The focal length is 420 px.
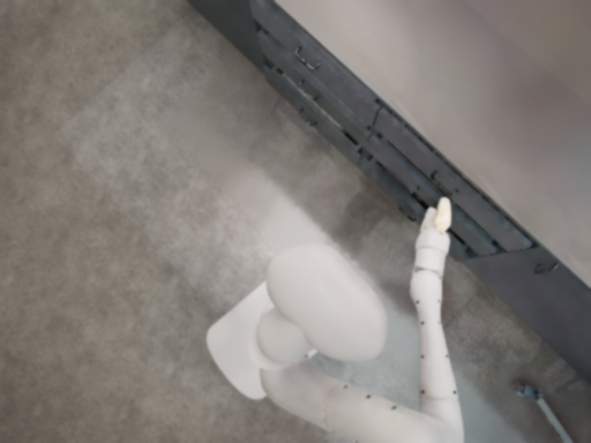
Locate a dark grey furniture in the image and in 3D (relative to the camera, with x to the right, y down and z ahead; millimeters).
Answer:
(343, 147), at (207, -322, 1803)

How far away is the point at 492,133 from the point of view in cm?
112.1

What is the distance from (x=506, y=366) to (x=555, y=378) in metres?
0.215

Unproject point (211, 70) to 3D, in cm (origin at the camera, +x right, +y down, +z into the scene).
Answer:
(-42.7, -76.9, 212.9)

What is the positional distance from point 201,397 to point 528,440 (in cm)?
144.1

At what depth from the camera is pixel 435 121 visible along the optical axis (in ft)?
3.720

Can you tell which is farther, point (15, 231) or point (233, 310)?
point (15, 231)

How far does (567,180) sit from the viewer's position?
109.2 centimetres

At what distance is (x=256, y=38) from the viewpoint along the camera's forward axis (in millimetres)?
1670

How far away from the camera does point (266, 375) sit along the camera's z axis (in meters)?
1.096

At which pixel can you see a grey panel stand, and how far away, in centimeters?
(533, 392), 173.6 centimeters

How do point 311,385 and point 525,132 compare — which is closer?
point 311,385

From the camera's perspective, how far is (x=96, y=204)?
205.7cm

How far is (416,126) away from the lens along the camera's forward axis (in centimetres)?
113.5

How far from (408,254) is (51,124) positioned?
1897mm

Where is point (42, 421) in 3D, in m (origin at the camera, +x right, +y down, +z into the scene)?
(-1.164, 0.920, 1.917)

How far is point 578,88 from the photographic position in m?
1.127

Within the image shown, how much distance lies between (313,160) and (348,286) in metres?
1.472

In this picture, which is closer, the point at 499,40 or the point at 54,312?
the point at 499,40
